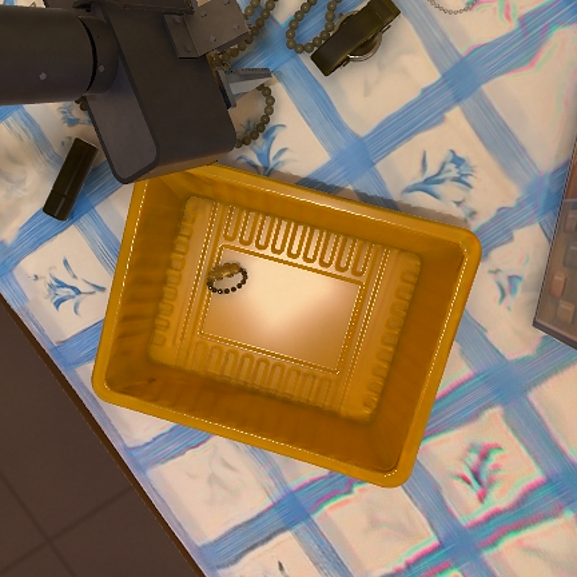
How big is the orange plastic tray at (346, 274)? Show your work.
Actual span ≈ 27.6 cm
Edges: (116, 263), (445, 364)
Span in the image = sqrt((445 - 116)^2 + (364 - 263)^2) = 344 px
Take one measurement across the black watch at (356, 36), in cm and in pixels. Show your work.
Actual span ≈ 4.0 cm
Edges: (336, 23), (376, 50)
Span in the image = sqrt((376 - 336)^2 + (50 - 23)^2) = 48 px
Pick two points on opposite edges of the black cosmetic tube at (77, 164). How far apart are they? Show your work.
Actual span ≈ 5.2 cm
Edges: (64, 194), (88, 141)
Span in the image = sqrt((88 - 64)^2 + (194 - 141)^2) = 58 px
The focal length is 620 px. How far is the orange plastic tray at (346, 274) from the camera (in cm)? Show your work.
Distance = focal length * actual span / span in the image = 620 * 27.6 / 344 = 49.7 cm
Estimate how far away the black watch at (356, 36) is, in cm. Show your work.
Distance = focal length * actual span / span in the image = 620 * 4.0 / 48 = 51.7 cm
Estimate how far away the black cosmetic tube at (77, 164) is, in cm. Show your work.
Distance = focal length * actual span / span in the image = 620 * 5.2 / 58 = 55.6 cm
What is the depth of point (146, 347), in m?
0.577
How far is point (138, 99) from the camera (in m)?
0.345
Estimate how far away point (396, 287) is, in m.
0.545
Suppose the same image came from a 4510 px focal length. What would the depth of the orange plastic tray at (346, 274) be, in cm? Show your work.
Distance = focal length * actual span / span in the image = 4510 * 27.6 / 344 = 361.8 cm
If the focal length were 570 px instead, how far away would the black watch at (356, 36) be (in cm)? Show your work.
Distance = focal length * actual span / span in the image = 570 * 4.0 / 48 = 47.5 cm
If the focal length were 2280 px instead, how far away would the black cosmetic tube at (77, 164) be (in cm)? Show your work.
Distance = focal length * actual span / span in the image = 2280 * 5.2 / 58 = 204.4 cm
